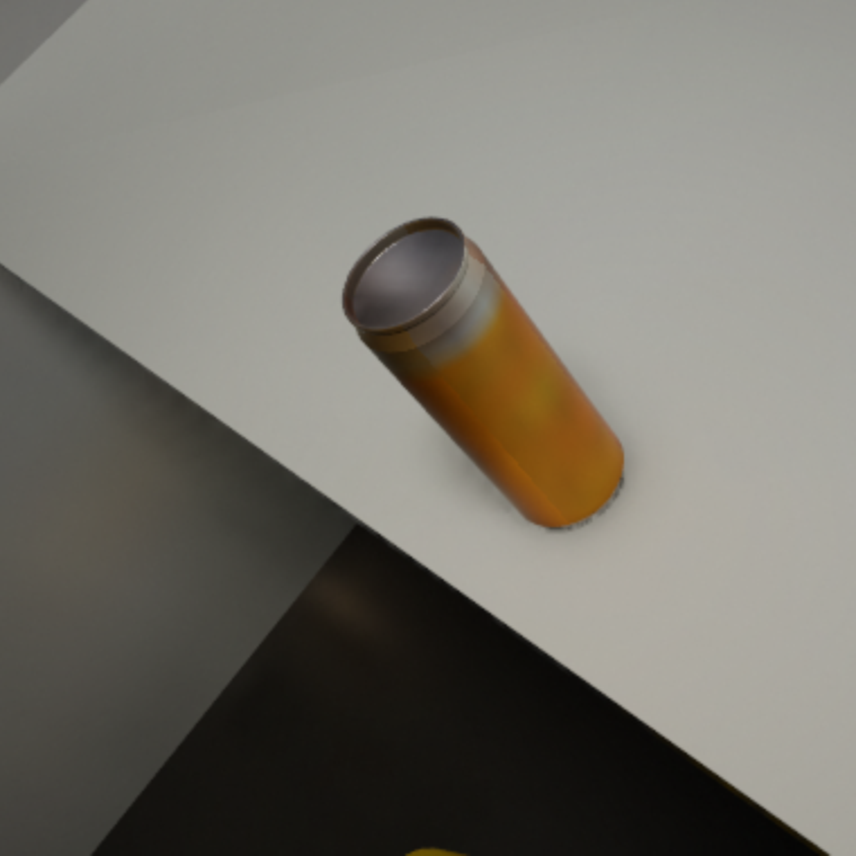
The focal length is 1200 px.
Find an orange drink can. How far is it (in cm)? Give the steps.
Position in the image: (503, 402)
Endpoints: (432, 416), (542, 334)
Apparent size = √((542 − 432)² + (416 − 334)²) = 137 px
Actual size ≈ 5.1 cm
Depth = focal length × actual size ÷ apparent size = 1200 × 5.1 ÷ 137 = 44.7 cm
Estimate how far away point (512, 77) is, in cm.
70.3
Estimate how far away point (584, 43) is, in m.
0.688
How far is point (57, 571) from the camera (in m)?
1.341
